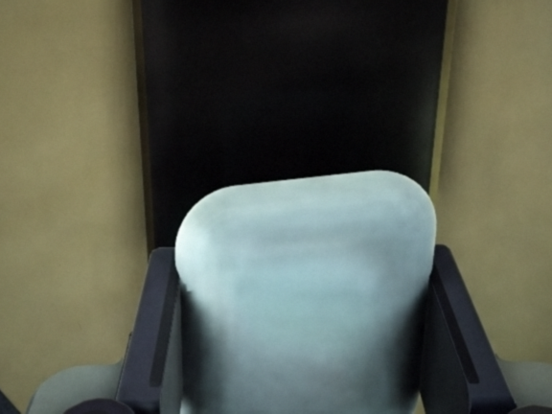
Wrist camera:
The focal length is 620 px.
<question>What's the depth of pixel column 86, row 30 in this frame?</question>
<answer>about 6 in</answer>
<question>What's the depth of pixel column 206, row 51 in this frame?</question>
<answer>about 6 in</answer>
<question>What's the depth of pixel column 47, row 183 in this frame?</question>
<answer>about 7 in</answer>
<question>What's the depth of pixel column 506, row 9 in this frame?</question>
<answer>about 6 in</answer>
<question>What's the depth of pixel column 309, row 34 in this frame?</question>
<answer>about 6 in</answer>
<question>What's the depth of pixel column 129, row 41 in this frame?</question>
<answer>about 6 in</answer>
